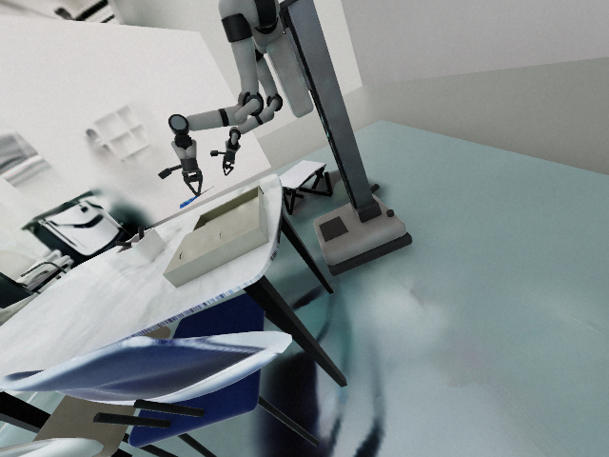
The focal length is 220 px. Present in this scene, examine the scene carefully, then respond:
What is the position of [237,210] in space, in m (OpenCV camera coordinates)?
(-0.186, -0.049, 0.620)

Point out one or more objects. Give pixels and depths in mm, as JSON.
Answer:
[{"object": "case", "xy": [241, 219], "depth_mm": 558}, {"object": "chair", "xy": [186, 394], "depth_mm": 458}, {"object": "square pen cup", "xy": [143, 252], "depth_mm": 699}, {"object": "low table", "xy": [299, 175], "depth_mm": 2262}]

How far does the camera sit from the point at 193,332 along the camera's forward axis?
798 mm

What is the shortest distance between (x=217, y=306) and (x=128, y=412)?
37.1cm

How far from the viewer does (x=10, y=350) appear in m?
0.63

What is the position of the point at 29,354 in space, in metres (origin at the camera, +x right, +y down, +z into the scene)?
(-0.687, 0.315, 0.559)

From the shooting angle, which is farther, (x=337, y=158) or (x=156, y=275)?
(x=337, y=158)

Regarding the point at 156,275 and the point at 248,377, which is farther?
the point at 156,275

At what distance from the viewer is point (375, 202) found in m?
1.27

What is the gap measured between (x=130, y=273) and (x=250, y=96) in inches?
29.30

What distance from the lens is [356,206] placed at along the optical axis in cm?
129.0

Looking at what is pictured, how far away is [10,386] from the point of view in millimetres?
315

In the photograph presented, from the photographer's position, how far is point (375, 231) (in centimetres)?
120.3

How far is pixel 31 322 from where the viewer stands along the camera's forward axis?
744 mm

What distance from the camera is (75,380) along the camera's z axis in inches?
12.32

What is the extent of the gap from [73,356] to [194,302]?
29.4 centimetres

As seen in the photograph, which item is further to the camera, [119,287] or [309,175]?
[309,175]

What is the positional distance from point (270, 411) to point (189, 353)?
18.30 inches
